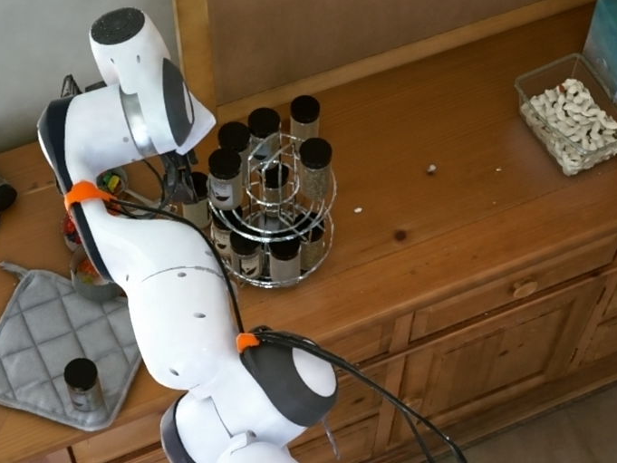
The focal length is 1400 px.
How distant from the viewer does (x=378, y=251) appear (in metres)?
2.069

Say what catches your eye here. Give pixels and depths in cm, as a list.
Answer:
- clear box (557,68): 217.3 cm
- silver spice stand (286,219): 208.4 cm

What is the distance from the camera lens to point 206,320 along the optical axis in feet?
4.878

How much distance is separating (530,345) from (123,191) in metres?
0.867

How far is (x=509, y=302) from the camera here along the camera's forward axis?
2329mm

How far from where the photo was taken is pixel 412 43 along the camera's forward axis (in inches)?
87.10

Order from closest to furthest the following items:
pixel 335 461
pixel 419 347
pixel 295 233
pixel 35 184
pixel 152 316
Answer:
1. pixel 152 316
2. pixel 295 233
3. pixel 35 184
4. pixel 419 347
5. pixel 335 461

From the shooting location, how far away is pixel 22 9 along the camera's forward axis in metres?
1.949

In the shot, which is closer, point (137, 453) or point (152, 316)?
point (152, 316)

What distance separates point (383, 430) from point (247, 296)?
0.677m

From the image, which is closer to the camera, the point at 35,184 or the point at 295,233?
the point at 295,233

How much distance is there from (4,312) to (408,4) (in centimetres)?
76.0

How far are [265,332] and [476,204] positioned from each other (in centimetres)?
71.1

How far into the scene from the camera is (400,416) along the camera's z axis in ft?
8.426

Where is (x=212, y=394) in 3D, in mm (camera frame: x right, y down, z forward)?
(-103, 176, 1502)

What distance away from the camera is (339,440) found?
2.516m

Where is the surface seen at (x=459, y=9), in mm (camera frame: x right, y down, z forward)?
(238, -349, 2196)

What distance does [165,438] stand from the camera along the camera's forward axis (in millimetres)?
1547
